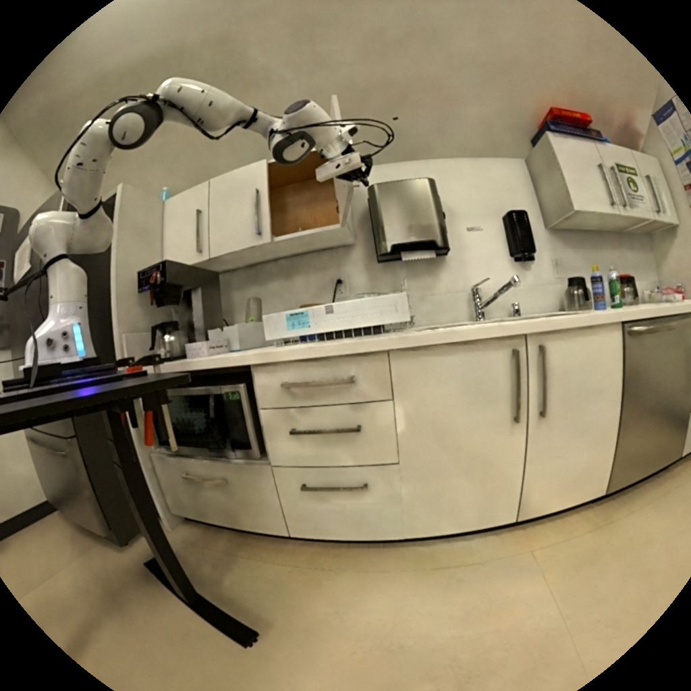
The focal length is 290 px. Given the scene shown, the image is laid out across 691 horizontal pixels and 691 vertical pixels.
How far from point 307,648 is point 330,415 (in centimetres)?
78.5

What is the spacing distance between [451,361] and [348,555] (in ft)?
2.846

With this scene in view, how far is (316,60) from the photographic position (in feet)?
2.772

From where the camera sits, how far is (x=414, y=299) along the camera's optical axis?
4.621 ft

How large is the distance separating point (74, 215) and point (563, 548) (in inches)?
73.27

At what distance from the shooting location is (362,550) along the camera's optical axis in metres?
0.965

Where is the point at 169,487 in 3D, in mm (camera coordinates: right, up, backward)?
(-850, -684, -1081)

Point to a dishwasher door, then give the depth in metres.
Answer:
(640,448), 0.687 metres

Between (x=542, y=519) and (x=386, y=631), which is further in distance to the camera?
(x=542, y=519)

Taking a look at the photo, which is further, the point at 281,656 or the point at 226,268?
the point at 226,268

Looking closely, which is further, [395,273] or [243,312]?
[243,312]

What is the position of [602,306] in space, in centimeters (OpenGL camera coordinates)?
(111.8, 16.9, -88.7)

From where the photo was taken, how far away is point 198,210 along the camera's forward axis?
4.005ft

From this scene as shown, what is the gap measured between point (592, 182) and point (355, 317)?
1.405 m

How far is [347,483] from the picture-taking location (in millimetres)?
916

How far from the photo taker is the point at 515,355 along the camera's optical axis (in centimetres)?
76.8

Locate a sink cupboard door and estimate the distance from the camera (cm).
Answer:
[460,419], 83.6 cm

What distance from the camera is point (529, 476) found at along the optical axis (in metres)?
0.801

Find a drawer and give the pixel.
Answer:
(326, 495)

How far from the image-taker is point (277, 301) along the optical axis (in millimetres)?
1551
